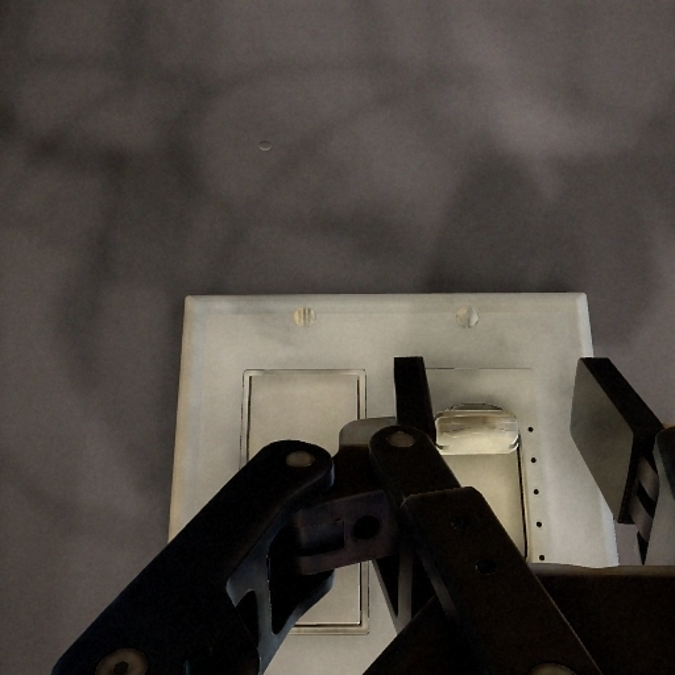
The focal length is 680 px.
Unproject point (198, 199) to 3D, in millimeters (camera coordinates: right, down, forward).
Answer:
(-43, -42, 209)

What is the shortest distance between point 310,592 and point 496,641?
0.051 meters

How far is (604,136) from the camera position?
0.698 ft

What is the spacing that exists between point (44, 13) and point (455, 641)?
238mm

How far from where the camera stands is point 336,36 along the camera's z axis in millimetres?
226

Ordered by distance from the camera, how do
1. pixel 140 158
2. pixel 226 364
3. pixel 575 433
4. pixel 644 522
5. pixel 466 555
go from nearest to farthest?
pixel 466 555 → pixel 644 522 → pixel 575 433 → pixel 226 364 → pixel 140 158

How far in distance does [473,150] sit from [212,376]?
10.6 centimetres

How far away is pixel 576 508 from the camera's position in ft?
0.573

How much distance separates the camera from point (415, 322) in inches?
7.50

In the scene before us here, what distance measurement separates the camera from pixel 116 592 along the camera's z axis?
175 mm

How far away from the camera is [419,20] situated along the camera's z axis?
228 mm

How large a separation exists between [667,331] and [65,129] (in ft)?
0.634

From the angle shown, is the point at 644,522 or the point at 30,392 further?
the point at 30,392

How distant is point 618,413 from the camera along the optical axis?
137mm

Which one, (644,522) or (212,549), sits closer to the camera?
(212,549)

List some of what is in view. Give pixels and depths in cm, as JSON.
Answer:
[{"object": "slider switch", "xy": [451, 431], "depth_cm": 17.4}]

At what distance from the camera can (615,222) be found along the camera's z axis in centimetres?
20.4

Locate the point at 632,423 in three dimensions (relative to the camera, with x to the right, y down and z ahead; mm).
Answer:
(57, 17, 132)
